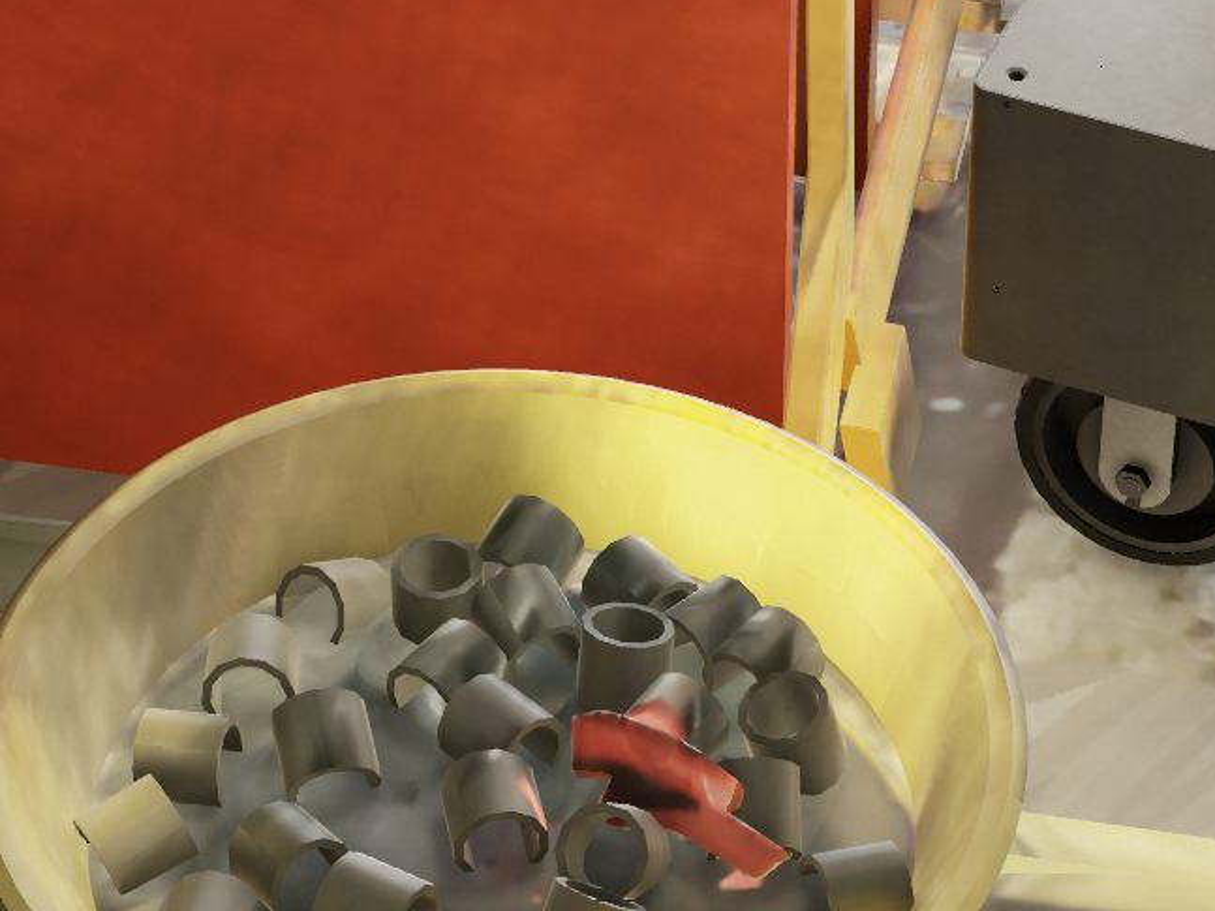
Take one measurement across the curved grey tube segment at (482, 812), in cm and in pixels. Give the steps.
Real size ≈ 3.7 cm
Edges: (445, 821), (540, 799)
Size in pixels = √((540 - 445)² + (821 - 799)²) = 98 px
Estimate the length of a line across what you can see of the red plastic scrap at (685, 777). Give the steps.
Real size ≈ 3.3 cm
Edges: (662, 826), (699, 751)
Size in pixels = √((699 - 662)² + (826 - 751)²) = 84 px
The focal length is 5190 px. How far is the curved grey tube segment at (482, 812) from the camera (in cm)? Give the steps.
Depth = focal length × real size / size in pixels = 5190 × 3.7 / 98 = 195.9 cm
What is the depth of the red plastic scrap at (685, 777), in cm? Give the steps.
Depth = focal length × real size / size in pixels = 5190 × 3.3 / 84 = 203.9 cm
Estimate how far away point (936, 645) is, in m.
2.053
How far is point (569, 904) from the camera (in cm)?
193.6
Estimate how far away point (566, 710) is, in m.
2.063
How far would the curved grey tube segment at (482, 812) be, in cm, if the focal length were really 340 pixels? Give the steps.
Depth = focal length × real size / size in pixels = 340 × 3.7 / 98 = 12.8 cm
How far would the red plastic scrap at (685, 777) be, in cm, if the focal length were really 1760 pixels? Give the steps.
Depth = focal length × real size / size in pixels = 1760 × 3.3 / 84 = 69.1 cm
